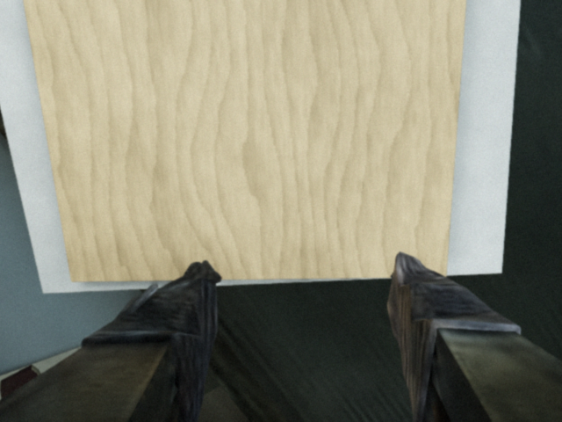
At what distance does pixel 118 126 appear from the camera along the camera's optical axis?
0.472 feet

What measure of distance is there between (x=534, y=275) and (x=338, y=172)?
24.4 centimetres

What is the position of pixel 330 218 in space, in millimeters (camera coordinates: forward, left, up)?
(150, -11, -2)

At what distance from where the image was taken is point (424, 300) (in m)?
0.101

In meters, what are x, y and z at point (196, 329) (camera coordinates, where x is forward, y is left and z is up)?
(0.099, 0.013, -0.018)

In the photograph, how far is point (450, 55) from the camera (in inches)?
5.34

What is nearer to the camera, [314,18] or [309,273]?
[314,18]

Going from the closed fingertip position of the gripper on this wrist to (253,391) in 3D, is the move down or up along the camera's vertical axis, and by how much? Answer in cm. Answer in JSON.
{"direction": "down", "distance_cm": 9.6}

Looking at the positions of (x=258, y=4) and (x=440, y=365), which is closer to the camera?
(x=440, y=365)

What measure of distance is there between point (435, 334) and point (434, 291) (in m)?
0.011

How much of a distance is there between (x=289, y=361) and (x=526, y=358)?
0.304m

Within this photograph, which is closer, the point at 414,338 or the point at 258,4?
the point at 414,338

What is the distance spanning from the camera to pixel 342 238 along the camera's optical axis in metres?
0.152

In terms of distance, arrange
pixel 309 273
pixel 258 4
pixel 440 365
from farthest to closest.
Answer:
pixel 309 273
pixel 258 4
pixel 440 365

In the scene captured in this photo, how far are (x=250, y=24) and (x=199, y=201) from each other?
0.135 ft

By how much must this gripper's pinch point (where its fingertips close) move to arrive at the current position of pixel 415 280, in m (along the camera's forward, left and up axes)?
(-0.012, -0.018, -0.001)

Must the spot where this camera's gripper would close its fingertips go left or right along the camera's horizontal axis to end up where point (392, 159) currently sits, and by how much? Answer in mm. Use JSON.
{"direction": "right", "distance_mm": 20}

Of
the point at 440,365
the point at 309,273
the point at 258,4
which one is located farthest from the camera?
the point at 309,273

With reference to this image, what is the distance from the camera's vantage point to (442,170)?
0.145 meters

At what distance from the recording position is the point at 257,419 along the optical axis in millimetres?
395

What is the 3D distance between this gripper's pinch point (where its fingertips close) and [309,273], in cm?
3.4

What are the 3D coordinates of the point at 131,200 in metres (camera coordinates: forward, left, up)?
(0.150, 0.034, 0.002)

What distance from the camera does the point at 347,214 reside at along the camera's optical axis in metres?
0.150

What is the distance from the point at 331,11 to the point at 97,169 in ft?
0.202

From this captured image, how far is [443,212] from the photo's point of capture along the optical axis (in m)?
0.149

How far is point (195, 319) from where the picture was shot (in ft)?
0.329

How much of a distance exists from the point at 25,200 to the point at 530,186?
0.257 meters
